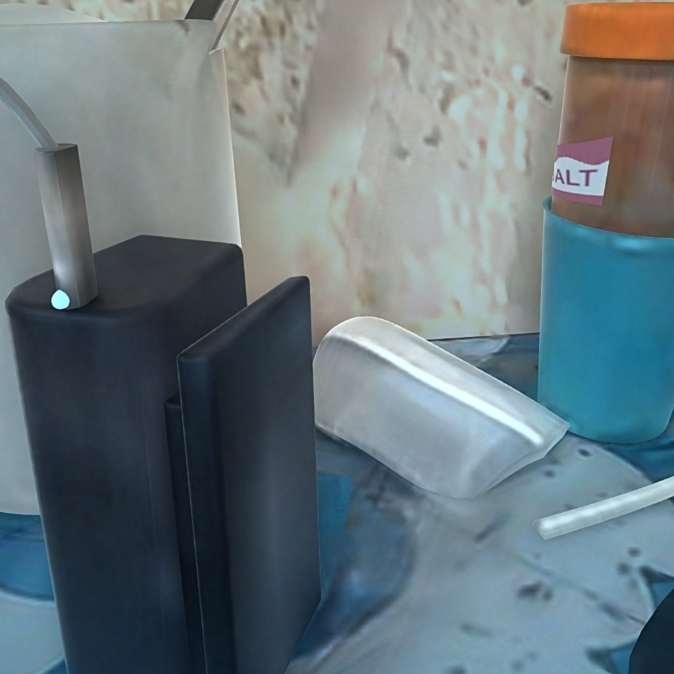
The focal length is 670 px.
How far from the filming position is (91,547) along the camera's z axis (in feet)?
0.528

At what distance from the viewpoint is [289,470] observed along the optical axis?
0.175 meters

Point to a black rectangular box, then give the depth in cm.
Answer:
(197,415), 13.6 cm

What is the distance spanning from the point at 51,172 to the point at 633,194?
0.206m

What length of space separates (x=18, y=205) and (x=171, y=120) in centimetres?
5.2

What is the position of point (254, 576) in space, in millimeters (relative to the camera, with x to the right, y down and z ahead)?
(-20, 58, 164)

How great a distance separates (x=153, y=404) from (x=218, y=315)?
32 mm

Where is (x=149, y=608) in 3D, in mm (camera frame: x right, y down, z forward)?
(-46, 66, 164)

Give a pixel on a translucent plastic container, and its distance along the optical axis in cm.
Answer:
[402,400], 28.8 cm

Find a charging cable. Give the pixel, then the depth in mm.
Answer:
[69,241], 138 mm

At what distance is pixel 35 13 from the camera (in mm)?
193

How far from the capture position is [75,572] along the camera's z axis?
0.165 metres

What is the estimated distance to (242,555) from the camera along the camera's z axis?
157 millimetres

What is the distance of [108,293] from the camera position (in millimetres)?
151

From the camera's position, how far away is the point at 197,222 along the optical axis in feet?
0.747

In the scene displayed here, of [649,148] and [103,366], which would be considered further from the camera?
[649,148]

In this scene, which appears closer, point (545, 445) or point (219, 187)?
point (219, 187)

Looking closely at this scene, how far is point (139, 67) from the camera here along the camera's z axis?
196mm

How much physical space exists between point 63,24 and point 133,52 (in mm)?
19

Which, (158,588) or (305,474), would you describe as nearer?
(158,588)
